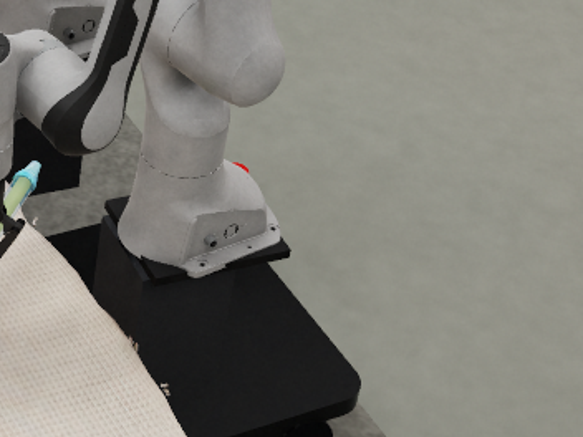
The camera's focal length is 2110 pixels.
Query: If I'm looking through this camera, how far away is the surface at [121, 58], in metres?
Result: 2.43
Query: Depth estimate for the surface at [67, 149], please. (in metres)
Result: 2.46
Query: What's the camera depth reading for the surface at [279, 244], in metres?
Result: 2.89
